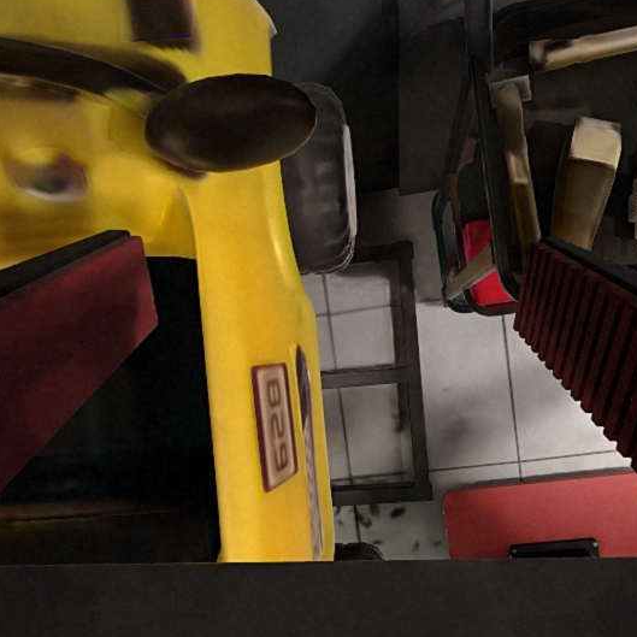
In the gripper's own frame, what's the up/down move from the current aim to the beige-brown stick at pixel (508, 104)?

up: 0.053 metres

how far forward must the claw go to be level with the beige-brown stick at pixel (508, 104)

0.378 metres

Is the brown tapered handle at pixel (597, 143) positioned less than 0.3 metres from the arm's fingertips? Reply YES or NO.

NO

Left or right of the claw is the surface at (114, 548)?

left

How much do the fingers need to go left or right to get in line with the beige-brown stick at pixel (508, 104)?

right: 0.159 metres

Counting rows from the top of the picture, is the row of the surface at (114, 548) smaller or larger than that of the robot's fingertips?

larger

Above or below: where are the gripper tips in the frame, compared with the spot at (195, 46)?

below

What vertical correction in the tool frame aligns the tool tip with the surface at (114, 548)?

down: 0.261 metres

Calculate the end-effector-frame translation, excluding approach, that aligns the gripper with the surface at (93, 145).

left: 0.146 metres / up: 0.024 metres

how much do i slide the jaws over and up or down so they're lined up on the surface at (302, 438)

left: 0.032 metres / down: 0.175 metres

